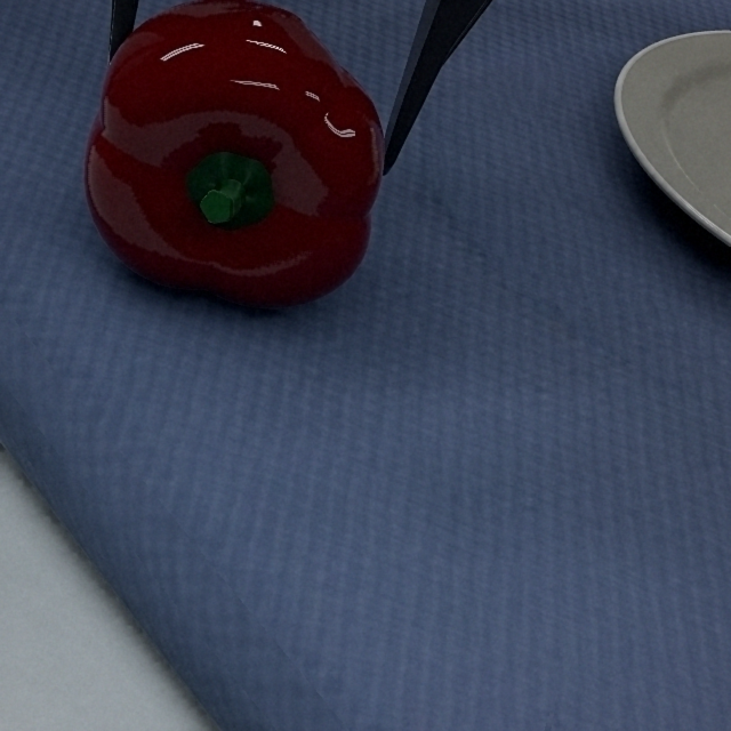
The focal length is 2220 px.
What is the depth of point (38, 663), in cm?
52.0
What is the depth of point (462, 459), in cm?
55.3
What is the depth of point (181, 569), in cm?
51.2
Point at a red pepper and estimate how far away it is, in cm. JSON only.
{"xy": [230, 99], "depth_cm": 54.1}
